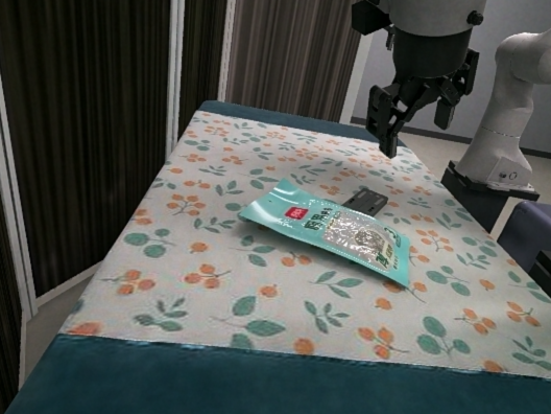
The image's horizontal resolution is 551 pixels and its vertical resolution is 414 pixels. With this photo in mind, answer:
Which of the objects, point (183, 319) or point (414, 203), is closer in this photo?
point (183, 319)

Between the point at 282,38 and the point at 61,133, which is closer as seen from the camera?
the point at 61,133

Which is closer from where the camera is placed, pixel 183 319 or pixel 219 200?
pixel 183 319

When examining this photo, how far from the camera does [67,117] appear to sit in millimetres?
1169

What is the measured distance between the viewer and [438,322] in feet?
1.67

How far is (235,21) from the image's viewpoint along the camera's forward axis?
6.048 feet

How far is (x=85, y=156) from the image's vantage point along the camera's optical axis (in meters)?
1.27

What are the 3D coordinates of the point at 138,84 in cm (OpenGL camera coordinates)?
(-47.5, 42.6, -135.1)

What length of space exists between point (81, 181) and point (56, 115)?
240mm

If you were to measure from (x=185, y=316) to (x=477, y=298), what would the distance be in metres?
0.44

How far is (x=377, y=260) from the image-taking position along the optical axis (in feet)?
1.90

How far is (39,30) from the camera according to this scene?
1.01 meters

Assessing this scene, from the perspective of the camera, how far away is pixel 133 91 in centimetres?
134.3

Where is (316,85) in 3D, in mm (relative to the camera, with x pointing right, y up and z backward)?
(236, 689, -2139)

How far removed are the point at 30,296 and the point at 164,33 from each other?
3.245ft

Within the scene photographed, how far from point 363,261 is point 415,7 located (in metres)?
0.36

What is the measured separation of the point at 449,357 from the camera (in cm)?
45.6

